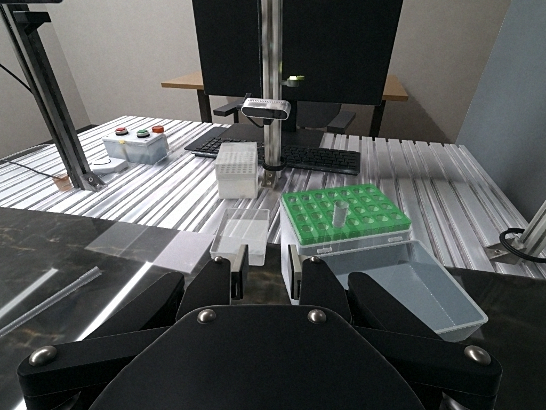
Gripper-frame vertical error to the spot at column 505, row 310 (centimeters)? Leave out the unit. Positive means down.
+13.7

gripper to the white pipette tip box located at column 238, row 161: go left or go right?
left

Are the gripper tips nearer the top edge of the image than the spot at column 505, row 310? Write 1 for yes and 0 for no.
1

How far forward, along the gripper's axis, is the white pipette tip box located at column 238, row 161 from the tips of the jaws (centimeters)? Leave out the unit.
36.7

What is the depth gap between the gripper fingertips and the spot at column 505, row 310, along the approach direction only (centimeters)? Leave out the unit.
13.8

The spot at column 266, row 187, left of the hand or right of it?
left

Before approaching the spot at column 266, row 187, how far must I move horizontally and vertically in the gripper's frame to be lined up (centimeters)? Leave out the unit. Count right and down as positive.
(-1.2, +2.7)

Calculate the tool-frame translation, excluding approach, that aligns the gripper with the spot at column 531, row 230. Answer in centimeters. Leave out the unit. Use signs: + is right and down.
(+38.1, +5.3)

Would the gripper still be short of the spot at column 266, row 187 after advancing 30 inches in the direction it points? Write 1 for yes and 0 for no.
0

